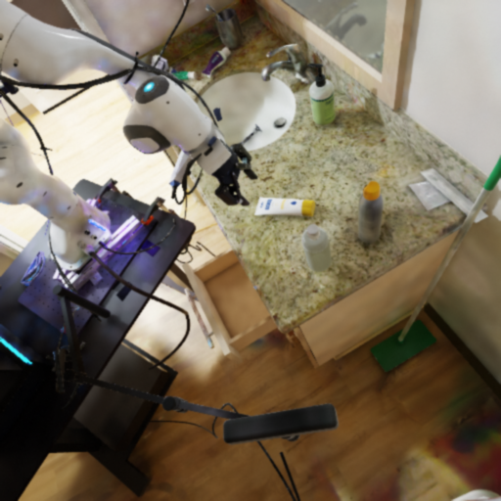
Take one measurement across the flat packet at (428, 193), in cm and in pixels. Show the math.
Actual size ~ 5.1 cm
Opposite edges: (420, 200), (436, 188)
Apparent size = sqrt((436 - 420)**2 + (200 - 188)**2) = 20 px
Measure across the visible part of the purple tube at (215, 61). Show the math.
Actual size ~ 10.9 cm
Opposite edges: (206, 76), (222, 51)
Apparent size = sqrt((222 - 206)**2 + (76 - 51)**2) = 30 px
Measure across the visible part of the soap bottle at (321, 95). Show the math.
Actual size ~ 17.9 cm
Opposite edges: (320, 63), (323, 125)
Apparent size = sqrt((323 - 320)**2 + (125 - 63)**2) = 62 px
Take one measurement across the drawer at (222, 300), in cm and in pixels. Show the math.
Actual size ~ 26.6 cm
Opposite edges: (201, 264), (248, 345)
Apparent size = sqrt((248 - 201)**2 + (345 - 264)**2) = 94 px
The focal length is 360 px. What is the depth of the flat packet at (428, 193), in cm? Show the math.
Distance from the camera = focal length * actual size / apparent size = 360 * 5.1 / 20 = 91.8 cm
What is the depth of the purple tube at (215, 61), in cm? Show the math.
Distance from the camera = focal length * actual size / apparent size = 360 * 10.9 / 30 = 130.8 cm
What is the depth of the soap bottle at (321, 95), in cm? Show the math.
Distance from the camera = focal length * actual size / apparent size = 360 * 17.9 / 62 = 103.9 cm
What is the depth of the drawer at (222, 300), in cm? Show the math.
Distance from the camera = focal length * actual size / apparent size = 360 * 26.6 / 94 = 101.9 cm
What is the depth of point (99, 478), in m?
1.590
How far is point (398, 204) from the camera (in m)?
0.909
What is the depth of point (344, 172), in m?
0.996
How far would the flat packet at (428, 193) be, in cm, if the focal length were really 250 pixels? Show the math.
Distance from the camera = focal length * actual size / apparent size = 250 * 5.1 / 20 = 63.8 cm
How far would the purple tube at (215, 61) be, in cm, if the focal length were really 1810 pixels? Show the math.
Distance from the camera = focal length * actual size / apparent size = 1810 * 10.9 / 30 = 657.6 cm
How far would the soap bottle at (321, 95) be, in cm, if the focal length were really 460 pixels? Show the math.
Distance from the camera = focal length * actual size / apparent size = 460 * 17.9 / 62 = 132.8 cm
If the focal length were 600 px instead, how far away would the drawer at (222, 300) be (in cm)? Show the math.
Distance from the camera = focal length * actual size / apparent size = 600 * 26.6 / 94 = 169.8 cm
